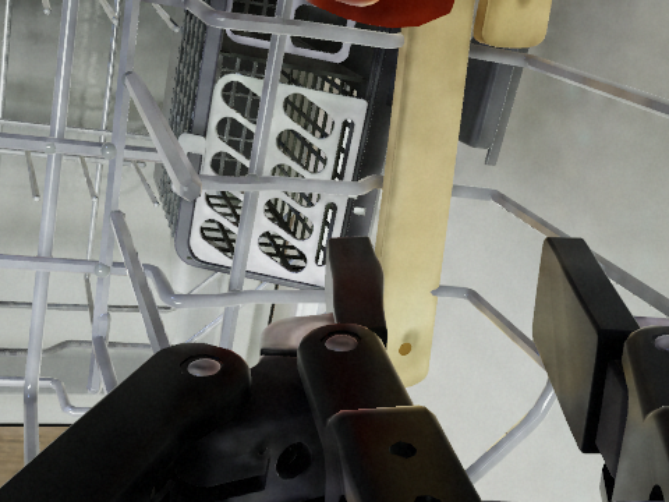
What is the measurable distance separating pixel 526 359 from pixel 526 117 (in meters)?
0.132

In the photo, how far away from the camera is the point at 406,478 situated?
0.307 ft

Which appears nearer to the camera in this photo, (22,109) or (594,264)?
(594,264)

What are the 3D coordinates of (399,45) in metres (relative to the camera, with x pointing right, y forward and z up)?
(0.017, 0.244, 0.054)

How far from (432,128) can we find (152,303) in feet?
0.338

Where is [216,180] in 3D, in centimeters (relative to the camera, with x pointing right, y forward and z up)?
(-3.0, 23.1, 1.8)

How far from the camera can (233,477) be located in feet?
0.399

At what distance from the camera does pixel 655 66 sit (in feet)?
1.371

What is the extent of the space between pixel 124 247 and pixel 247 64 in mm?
338

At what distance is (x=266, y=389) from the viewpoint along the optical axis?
0.124 meters

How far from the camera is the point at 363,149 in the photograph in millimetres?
410

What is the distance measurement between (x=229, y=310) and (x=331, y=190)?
43 millimetres

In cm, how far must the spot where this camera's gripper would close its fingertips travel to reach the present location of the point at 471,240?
38.9

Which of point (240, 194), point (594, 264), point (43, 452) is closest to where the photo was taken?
point (43, 452)

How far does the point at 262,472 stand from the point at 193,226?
307 millimetres

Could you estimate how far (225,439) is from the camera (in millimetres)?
118

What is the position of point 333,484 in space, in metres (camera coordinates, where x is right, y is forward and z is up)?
(0.000, 0.105, -0.026)

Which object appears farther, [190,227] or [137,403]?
[190,227]

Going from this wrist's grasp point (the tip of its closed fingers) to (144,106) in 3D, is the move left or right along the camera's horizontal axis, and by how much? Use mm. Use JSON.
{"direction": "left", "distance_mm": 63}

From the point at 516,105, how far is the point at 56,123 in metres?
0.341

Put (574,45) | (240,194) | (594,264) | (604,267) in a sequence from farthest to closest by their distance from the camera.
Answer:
1. (574,45)
2. (240,194)
3. (604,267)
4. (594,264)

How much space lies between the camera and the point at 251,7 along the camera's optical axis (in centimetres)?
53.1

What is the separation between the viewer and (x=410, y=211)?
0.879 ft

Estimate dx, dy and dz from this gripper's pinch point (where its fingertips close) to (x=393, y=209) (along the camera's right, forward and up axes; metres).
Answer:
(-0.005, 0.092, 0.018)

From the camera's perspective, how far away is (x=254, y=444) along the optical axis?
0.120m

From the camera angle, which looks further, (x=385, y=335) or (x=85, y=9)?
(x=85, y=9)

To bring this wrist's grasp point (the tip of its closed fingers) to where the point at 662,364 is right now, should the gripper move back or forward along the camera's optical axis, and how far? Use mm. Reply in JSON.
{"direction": "back", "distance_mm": 51}
